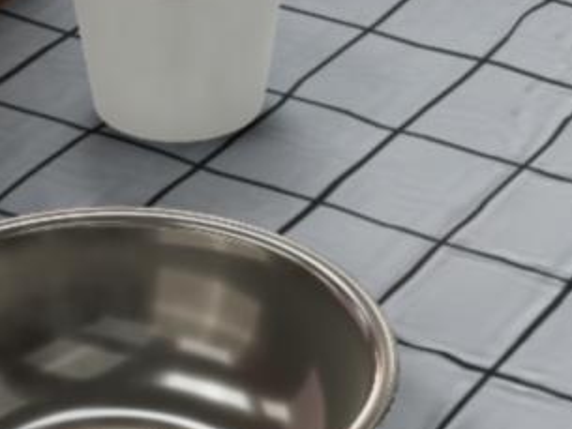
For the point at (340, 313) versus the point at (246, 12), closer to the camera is the point at (340, 313).
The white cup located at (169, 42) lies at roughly eighty centimetres from the camera.
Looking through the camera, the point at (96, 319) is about seventy-one centimetres away.
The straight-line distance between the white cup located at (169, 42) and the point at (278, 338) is thirteen centimetres.
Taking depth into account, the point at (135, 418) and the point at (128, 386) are one centimetre apart.
